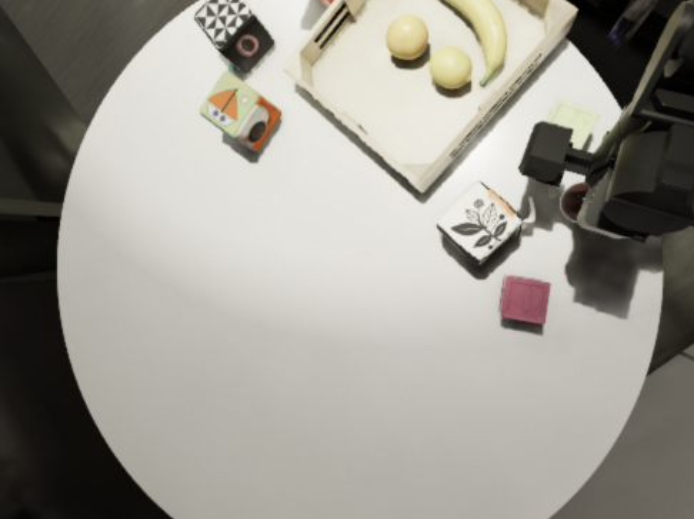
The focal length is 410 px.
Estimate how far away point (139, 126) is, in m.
0.735
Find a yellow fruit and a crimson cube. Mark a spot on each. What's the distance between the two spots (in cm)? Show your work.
Yellow fruit: at (447, 72), depth ≈ 55.0 cm
Crimson cube: at (534, 293), depth ≈ 51.3 cm
Difference in the image plane ≈ 30.9 cm
Depth difference = 55.0 − 51.3 = 3.7 cm
Straight-line distance = √(difference in the image plane² + depth difference²) = √(30.9² + 3.7²) = 31.1 cm
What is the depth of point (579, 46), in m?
1.212
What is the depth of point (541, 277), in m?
0.560
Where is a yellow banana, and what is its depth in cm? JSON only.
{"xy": [481, 12], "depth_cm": 55.2}
